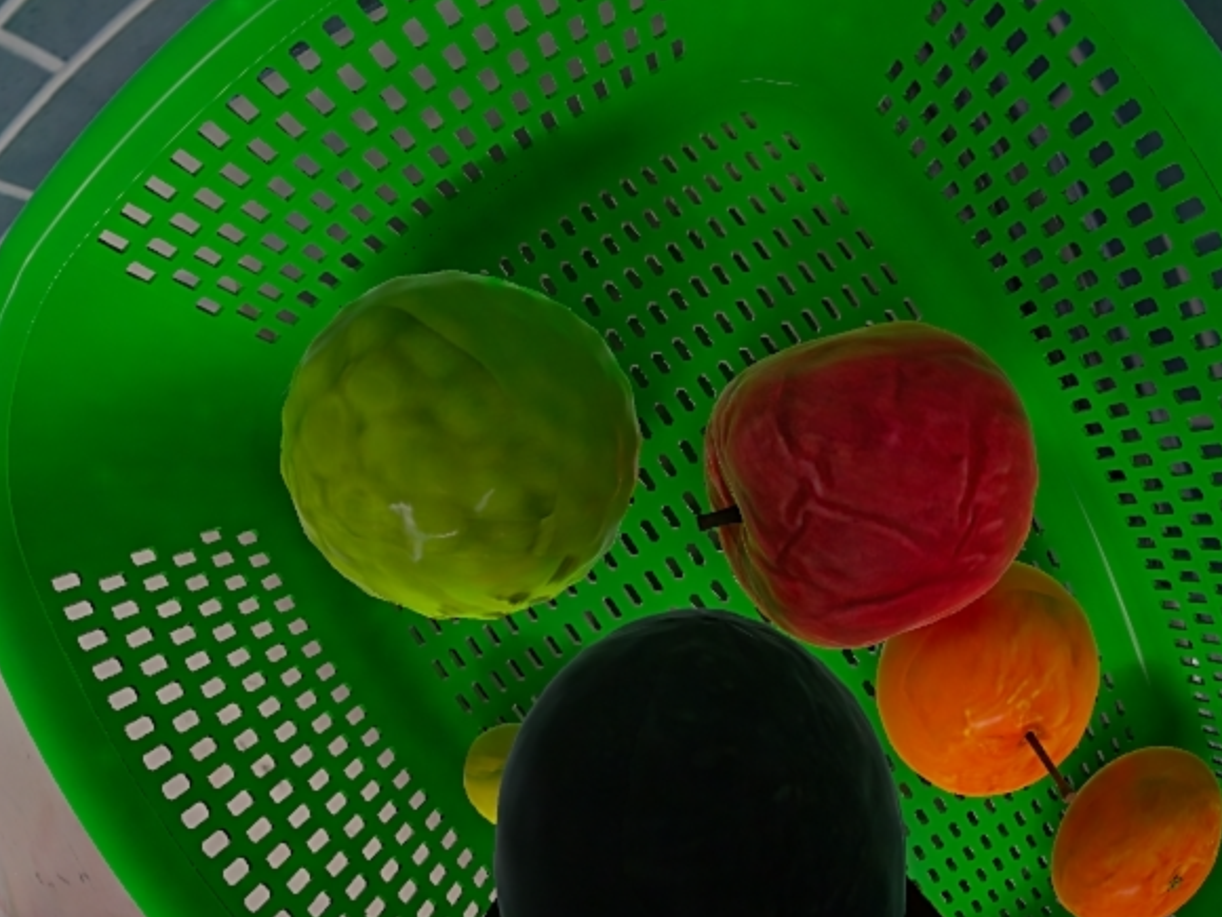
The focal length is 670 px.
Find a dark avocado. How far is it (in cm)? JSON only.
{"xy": [668, 882], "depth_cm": 5.5}
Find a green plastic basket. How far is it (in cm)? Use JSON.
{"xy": [81, 479], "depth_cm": 11.0}
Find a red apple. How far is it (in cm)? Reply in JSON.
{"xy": [824, 540], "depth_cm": 11.5}
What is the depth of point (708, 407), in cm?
17.2
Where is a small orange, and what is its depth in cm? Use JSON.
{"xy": [978, 736], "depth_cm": 13.8}
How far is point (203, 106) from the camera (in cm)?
8.3
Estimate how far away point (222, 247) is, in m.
0.12
